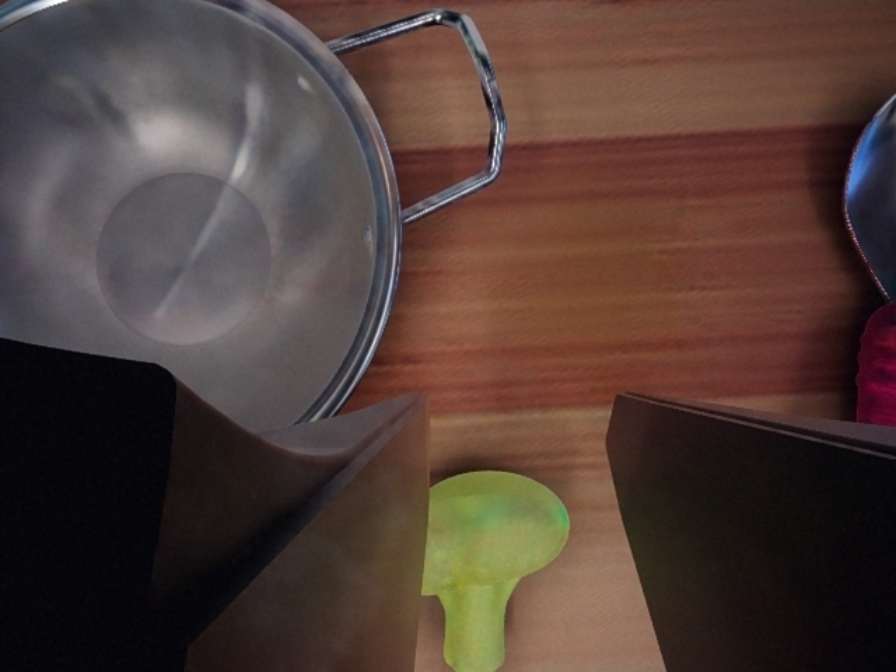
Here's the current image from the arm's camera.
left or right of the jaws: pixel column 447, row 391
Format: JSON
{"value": "left"}
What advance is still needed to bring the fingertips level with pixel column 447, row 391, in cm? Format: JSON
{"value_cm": 3.3}
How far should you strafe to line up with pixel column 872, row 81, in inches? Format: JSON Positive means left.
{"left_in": -3.3}
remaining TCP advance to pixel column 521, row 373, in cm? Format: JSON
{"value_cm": 3.5}
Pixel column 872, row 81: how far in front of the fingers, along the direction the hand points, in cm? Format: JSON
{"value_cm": 8.0}
